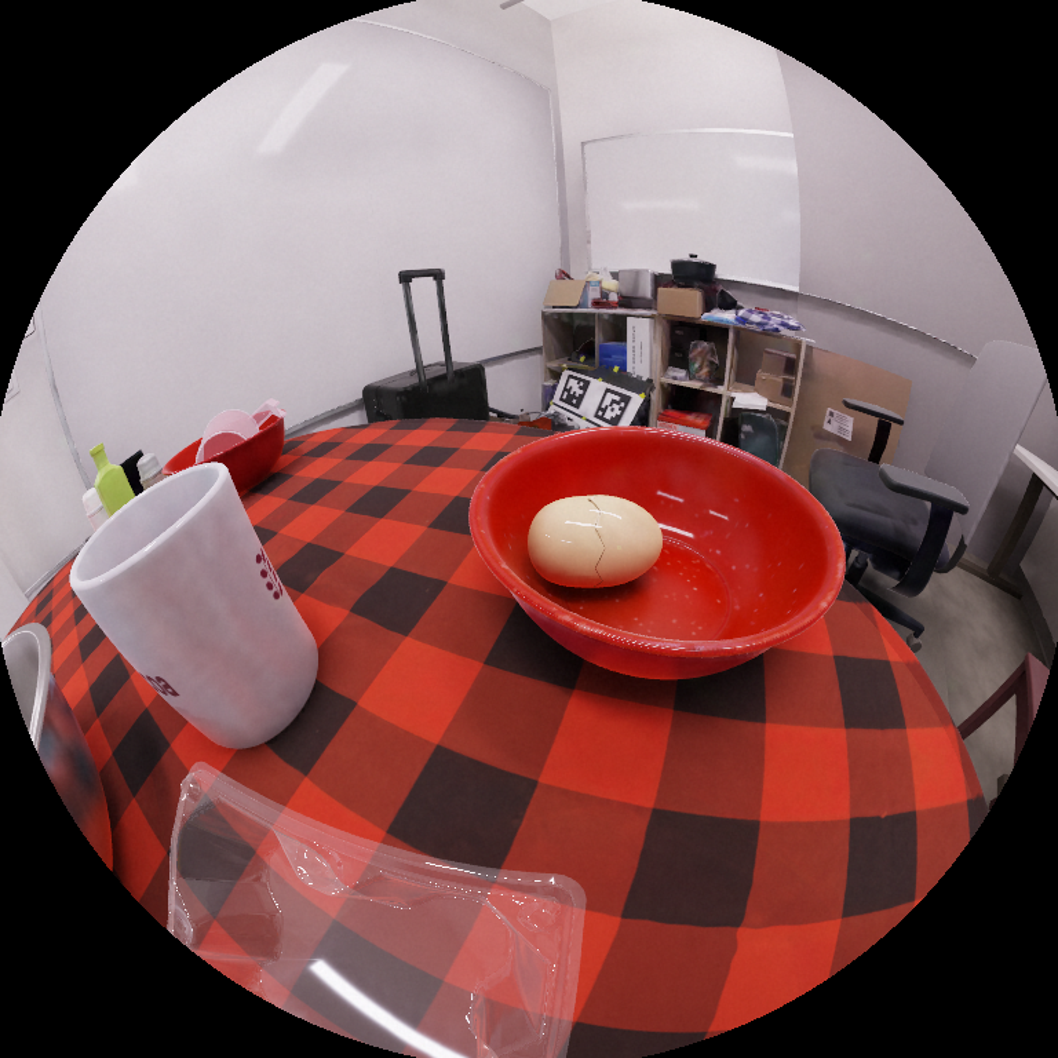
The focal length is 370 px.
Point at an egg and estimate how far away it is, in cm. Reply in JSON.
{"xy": [626, 518], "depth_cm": 15.7}
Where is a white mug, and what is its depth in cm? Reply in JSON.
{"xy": [185, 579], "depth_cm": 7.8}
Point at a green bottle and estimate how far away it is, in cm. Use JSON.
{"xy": [113, 496], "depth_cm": 22.5}
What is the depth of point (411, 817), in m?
0.10
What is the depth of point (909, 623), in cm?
74.3
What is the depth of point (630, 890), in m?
0.07
